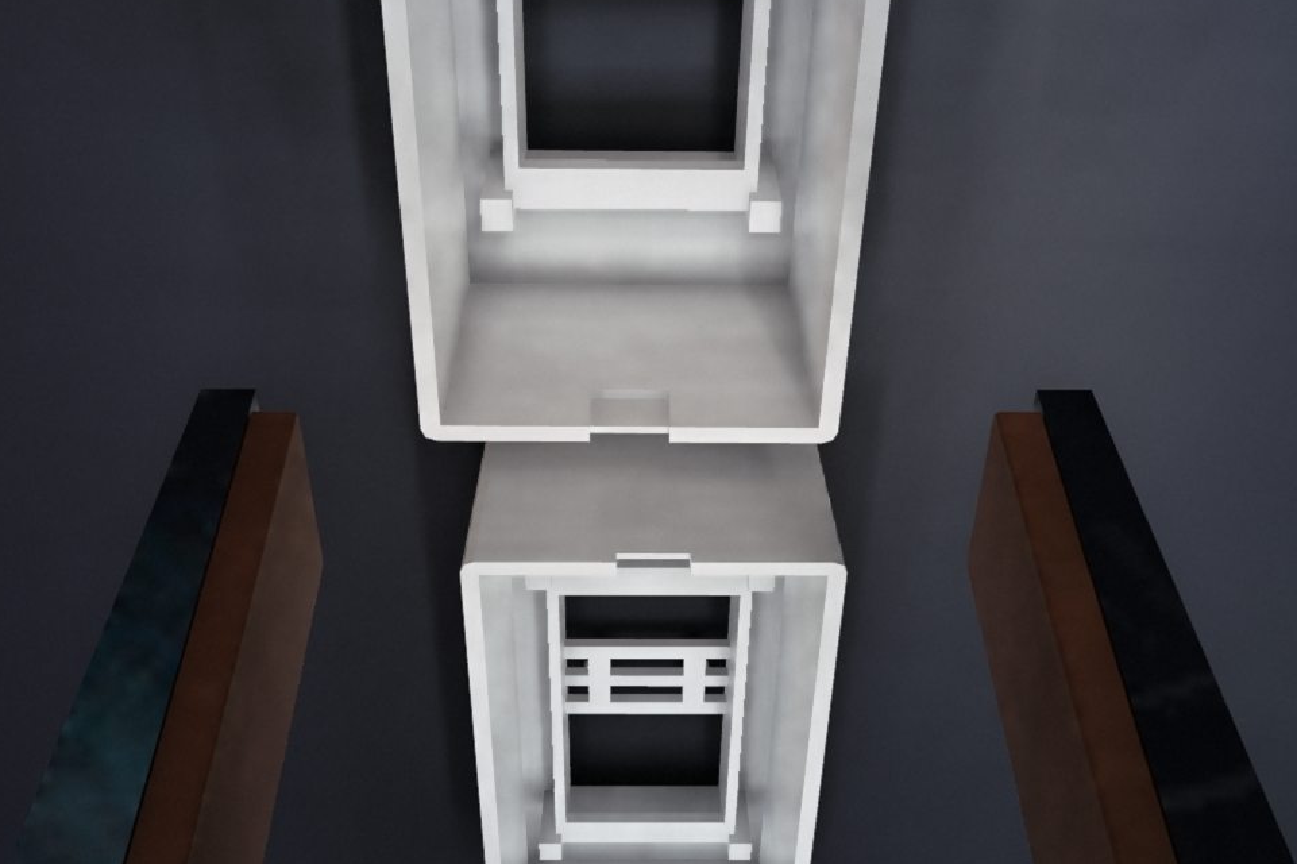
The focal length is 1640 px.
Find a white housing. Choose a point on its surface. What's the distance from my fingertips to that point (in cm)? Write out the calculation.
Where the fingertips would meet: pixel (645, 488), depth ≈ 11.6 cm
White housing: pixel (705, 502), depth ≈ 16.0 cm
Ahead = object depth − fingertip depth = 16.0 − 11.6 = 4.4 cm
Right of the fingertips ≈ 0.6 cm
Down from the fingertips ≈ 0.3 cm
Total distance = √(ahead² + right² + down²) = √(4.4² + 0.6² + 0.3²) = 4.5 cm
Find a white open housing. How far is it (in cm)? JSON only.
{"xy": [601, 315], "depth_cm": 15.4}
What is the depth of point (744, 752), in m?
0.204
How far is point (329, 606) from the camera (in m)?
0.190
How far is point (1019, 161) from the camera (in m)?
0.152
